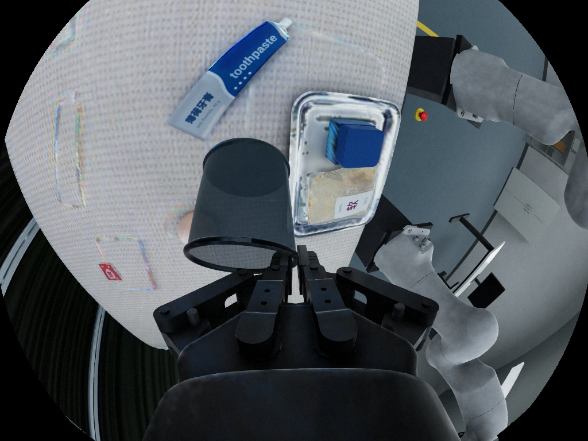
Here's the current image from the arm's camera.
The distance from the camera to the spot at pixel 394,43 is 20.9 centimeters.
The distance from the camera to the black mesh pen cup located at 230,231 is 11.6 centimeters.
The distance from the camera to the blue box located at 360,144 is 25.2 centimeters.
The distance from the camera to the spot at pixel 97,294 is 33.4 centimeters.
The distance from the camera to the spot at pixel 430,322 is 6.7 centimeters.
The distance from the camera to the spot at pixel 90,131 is 16.3 centimeters.
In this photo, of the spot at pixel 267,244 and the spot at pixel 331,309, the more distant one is the spot at pixel 267,244.
